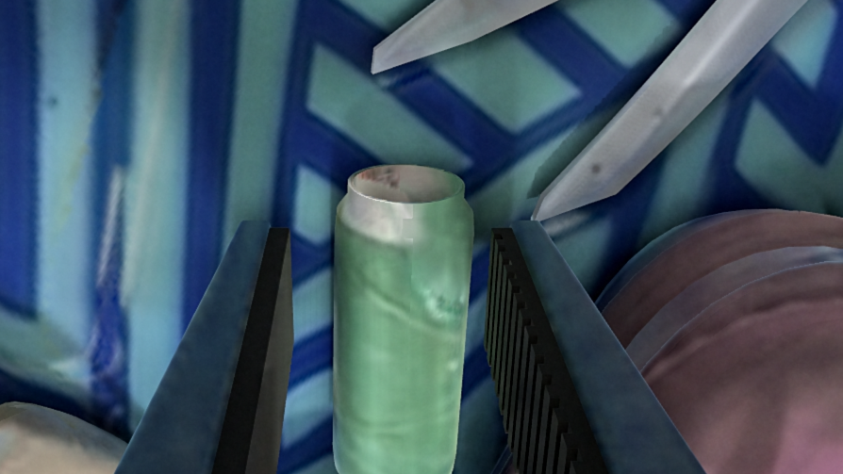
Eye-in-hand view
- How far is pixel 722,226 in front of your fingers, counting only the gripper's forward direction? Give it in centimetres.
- Roughly 0.6 cm ahead of the tips.
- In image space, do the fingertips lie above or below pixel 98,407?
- The fingertips appear above pixel 98,407 in the photo.
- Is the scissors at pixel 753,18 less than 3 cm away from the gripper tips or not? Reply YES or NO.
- NO
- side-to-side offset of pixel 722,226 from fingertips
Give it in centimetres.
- Maybe 5.2 cm to the right.
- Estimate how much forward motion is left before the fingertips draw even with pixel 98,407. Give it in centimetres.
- About 1.0 cm along the axis.
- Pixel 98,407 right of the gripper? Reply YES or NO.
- NO
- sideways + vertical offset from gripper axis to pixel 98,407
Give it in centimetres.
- It's 5.1 cm to the left and 2.9 cm down in the gripper's frame.
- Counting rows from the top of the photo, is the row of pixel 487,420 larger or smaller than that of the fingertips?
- The row number is larger for pixel 487,420.
